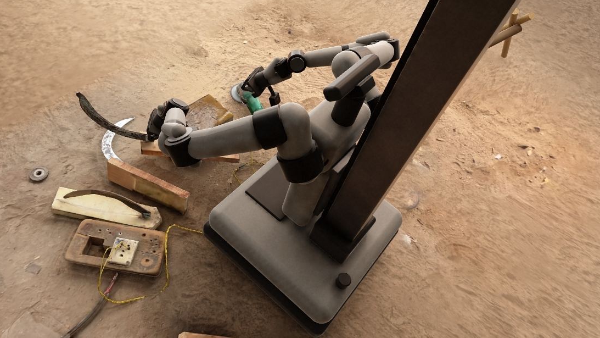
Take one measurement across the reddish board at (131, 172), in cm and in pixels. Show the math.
Actual size ~ 39.7 cm
Endpoints: (101, 148), (184, 214)
Size in pixels = sqrt((184 - 101)**2 + (214 - 148)**2) = 106 px
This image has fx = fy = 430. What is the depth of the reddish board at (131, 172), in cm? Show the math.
Distance from the camera = focal length * actual size / size in pixels = 430 * 39.7 / 106 = 161.0 cm
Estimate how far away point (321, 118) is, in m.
1.016
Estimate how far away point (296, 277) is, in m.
1.211
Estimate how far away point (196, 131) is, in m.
0.980
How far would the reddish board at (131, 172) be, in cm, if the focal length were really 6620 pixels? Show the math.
Distance from the camera = focal length * actual size / size in pixels = 6620 * 39.7 / 106 = 2479.4 cm
